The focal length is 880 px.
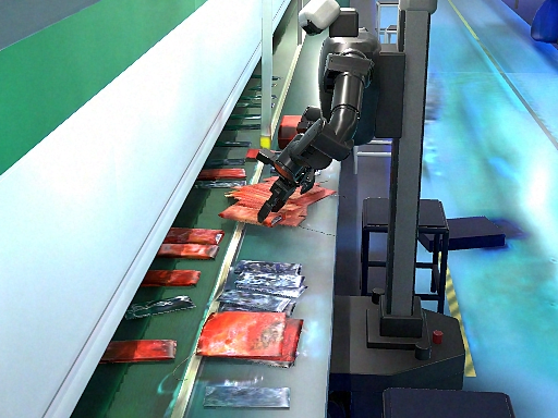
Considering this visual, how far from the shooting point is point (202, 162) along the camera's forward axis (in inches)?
89.11

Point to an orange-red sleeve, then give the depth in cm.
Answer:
(243, 214), 291.4 cm

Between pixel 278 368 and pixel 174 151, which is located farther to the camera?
pixel 278 368

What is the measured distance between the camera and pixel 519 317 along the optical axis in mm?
3894

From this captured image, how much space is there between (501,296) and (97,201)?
3.076 m

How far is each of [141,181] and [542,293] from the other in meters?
2.947

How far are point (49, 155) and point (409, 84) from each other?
72.92 inches

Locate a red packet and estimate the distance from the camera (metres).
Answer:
(134, 351), 2.166 metres

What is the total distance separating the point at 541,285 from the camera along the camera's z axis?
13.751 feet

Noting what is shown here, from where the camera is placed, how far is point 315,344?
7.315 ft

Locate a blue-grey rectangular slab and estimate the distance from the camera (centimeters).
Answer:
(228, 400), 198.4 centimeters

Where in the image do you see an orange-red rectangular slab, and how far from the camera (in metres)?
(219, 329), 2.259 metres

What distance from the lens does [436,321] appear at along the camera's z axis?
10.729 ft

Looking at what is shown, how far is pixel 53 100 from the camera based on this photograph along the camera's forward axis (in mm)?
2196

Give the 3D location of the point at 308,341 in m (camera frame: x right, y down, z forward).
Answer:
(0.076, 0.337, 2.245)

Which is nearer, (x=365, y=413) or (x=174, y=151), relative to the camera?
(x=174, y=151)

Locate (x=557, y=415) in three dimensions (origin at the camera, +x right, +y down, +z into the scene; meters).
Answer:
(1.006, 0.746, 3.189)

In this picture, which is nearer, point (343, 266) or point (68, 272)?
point (68, 272)

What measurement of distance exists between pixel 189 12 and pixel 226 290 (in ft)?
6.124

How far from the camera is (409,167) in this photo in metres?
2.891

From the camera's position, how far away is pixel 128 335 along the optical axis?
227.8cm
